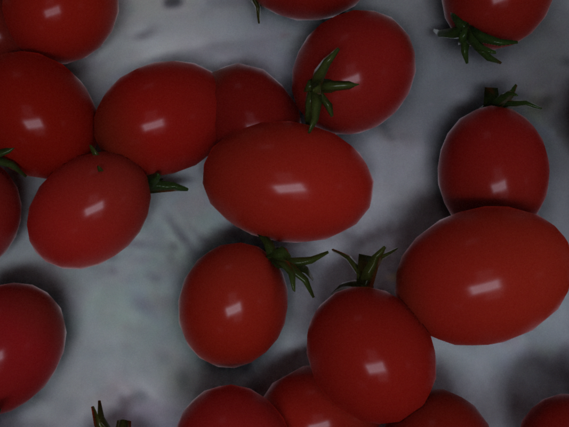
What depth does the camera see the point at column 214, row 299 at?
17.4 cm
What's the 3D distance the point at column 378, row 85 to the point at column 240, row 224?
4.2 cm
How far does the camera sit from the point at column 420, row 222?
20.2 cm
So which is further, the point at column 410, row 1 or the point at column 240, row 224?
the point at column 410, row 1
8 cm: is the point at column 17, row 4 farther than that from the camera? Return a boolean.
true
